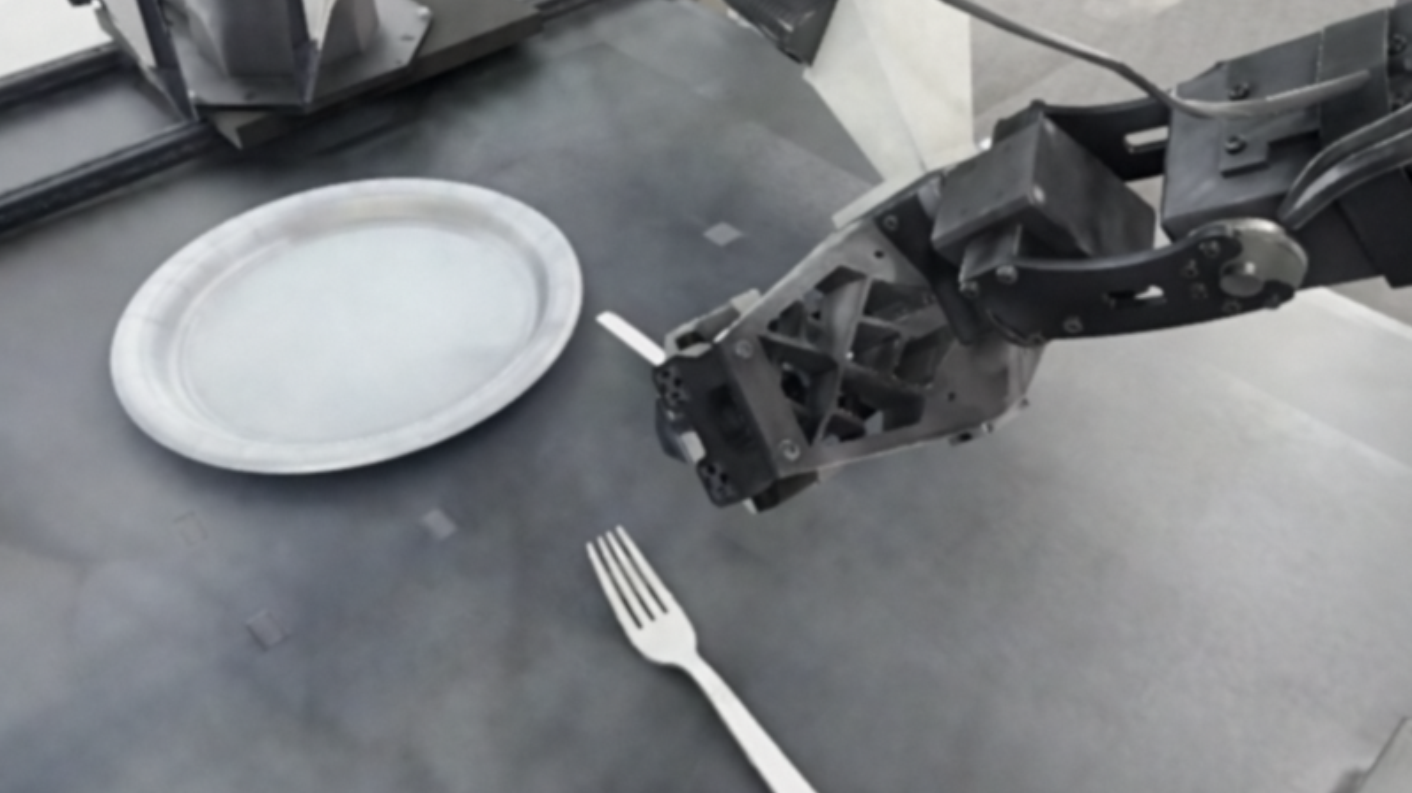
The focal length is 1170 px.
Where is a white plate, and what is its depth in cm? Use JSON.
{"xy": [284, 323], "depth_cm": 69.7}
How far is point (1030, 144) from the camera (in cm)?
29.0
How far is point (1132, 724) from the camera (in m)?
0.483
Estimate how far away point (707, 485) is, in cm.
33.2
